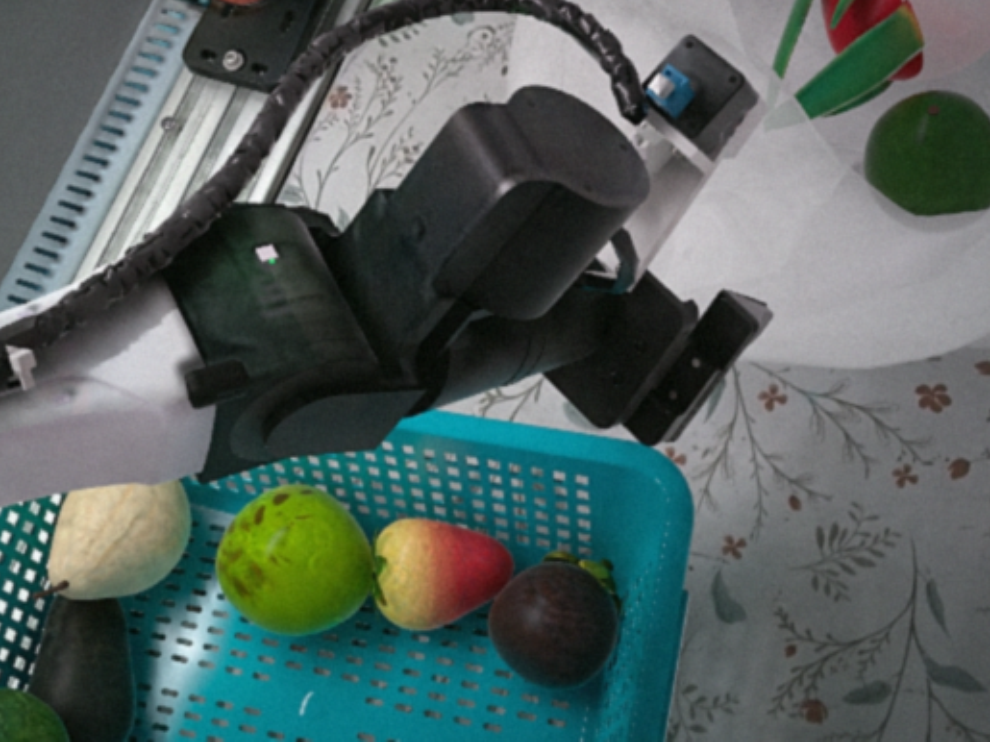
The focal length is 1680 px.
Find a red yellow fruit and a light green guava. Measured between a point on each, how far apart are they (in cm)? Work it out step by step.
Red yellow fruit: at (443, 571), depth ≈ 82.0 cm
Light green guava: at (289, 566), depth ≈ 81.2 cm
Gap in the image plane ≈ 7.5 cm
Depth gap = 82.0 - 81.2 = 0.8 cm
Total distance = sqrt(gap in the image plane^2 + depth gap^2) = sqrt(7.5^2 + 0.8^2) = 7.5 cm
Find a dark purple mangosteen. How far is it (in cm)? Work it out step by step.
Location: (581, 600)
Edge pixels: (541, 687), (566, 552)
Size in pixels = sqrt((566 - 541)^2 + (687 - 552)^2) = 137 px
Actual size ≈ 6.7 cm
Depth = focal length * actual size / size in pixels = 1680 * 6.7 / 137 = 82.2 cm
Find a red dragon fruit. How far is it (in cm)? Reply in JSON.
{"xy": [889, 54], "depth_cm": 86.2}
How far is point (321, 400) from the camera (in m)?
0.54
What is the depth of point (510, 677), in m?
0.84
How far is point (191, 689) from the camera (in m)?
0.87
